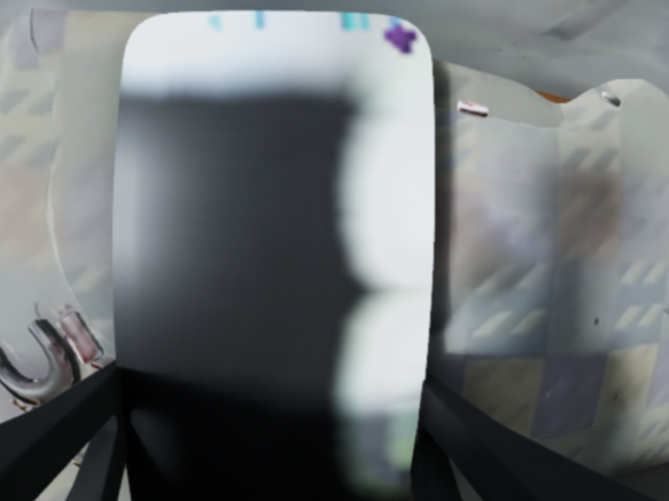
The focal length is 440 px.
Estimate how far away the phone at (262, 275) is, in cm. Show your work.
True size ~ 7.0 cm
Edges: (112, 275), (432, 275)
Size in pixels = 432 - 112 = 320 px
Depth = focal length * true size / size in pixels = 440 * 7.0 / 320 = 9.6 cm
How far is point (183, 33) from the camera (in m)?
0.091
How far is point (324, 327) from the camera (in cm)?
9.2
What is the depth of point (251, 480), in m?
0.092
